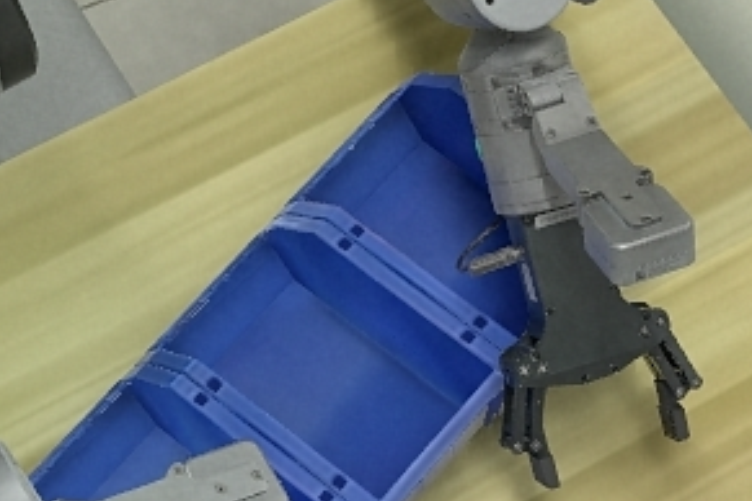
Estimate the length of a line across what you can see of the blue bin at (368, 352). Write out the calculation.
Physical span ≈ 16.9 cm
Edge pixels: (217, 278), (449, 462)
Apparent span = √((449 − 217)² + (462 − 278)²) = 296 px
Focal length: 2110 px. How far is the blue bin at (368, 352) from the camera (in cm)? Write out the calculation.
Depth = focal length × physical span / apparent span = 2110 × 16.9 / 296 = 120.5 cm
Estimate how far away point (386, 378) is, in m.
1.239
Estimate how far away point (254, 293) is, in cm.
124.3
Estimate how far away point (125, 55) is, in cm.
216.2
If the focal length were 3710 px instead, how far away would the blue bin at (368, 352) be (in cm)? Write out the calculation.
Depth = focal length × physical span / apparent span = 3710 × 16.9 / 296 = 211.8 cm
